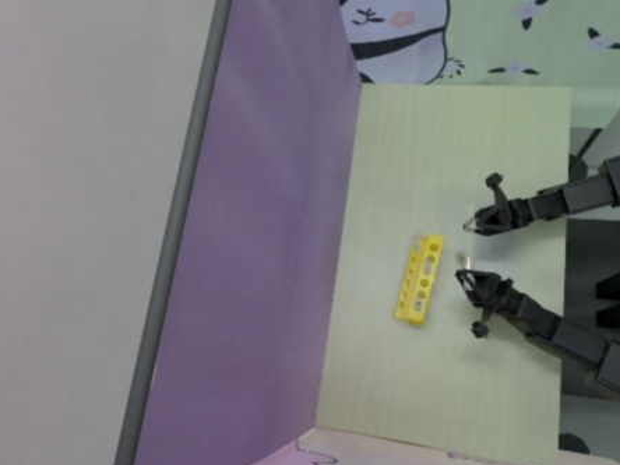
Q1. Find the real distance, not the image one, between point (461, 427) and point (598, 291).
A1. 0.78m.

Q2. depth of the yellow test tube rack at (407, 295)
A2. 1.42m.

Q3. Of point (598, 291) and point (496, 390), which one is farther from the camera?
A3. Point (598, 291).

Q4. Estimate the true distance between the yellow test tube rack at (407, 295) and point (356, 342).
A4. 0.19m.

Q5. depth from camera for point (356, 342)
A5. 1.43m.

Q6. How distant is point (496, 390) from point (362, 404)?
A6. 0.35m.

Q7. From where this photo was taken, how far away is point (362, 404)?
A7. 1.39m.

